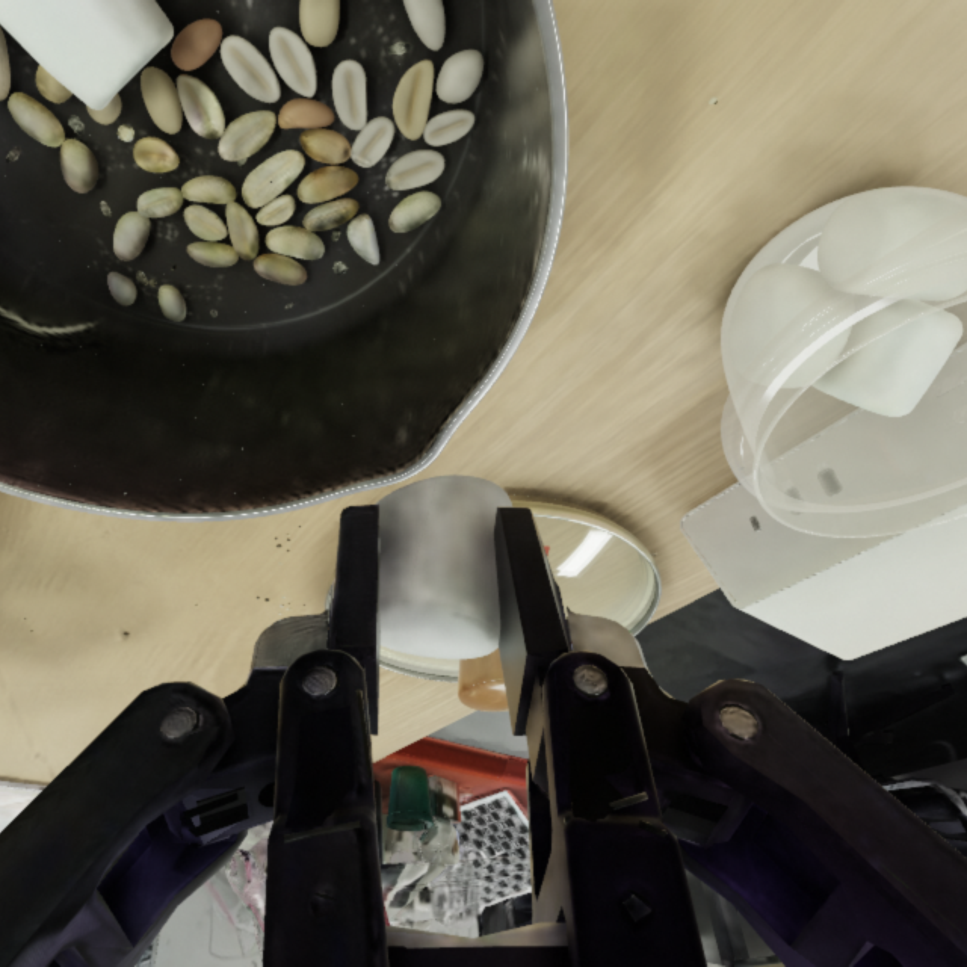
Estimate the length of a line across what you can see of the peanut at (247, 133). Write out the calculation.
Real size ≈ 1.7 cm
Edge pixels: (223, 158), (270, 111)
Size in the image = √((270 - 223)² + (158 - 111)²) = 66 px
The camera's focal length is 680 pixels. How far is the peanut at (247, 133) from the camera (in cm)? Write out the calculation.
Distance = focal length × real size / size in the image = 680 × 1.7 / 66 = 17.5 cm
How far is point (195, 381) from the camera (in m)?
0.21
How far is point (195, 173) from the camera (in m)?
0.18
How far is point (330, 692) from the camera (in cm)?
9.2
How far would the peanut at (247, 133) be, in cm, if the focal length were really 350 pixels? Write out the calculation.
Distance = focal length × real size / size in the image = 350 × 1.7 / 66 = 9.0 cm
